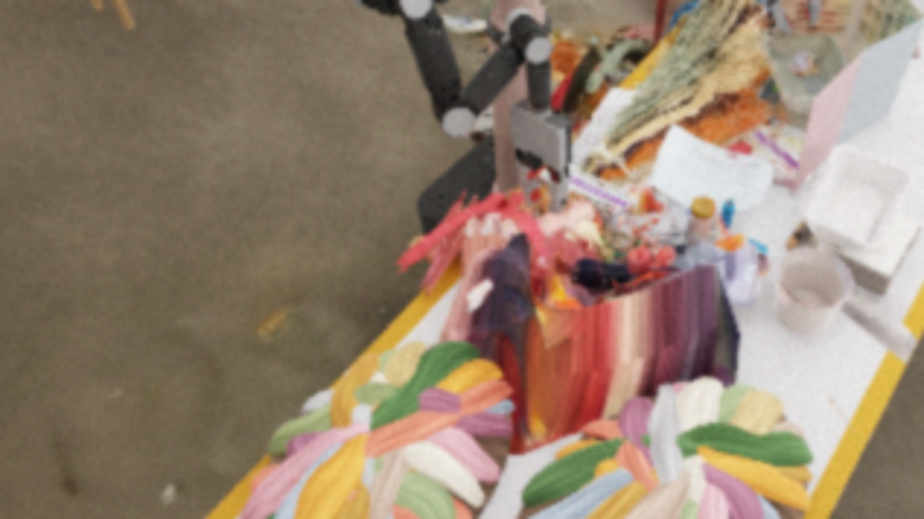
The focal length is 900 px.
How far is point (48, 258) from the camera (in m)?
2.85
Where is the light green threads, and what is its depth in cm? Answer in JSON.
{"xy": [701, 59], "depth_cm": 253.0}
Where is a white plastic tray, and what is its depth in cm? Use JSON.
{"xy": [838, 202], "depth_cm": 216.7}
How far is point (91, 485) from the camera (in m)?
2.40
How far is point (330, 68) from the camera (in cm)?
343.2
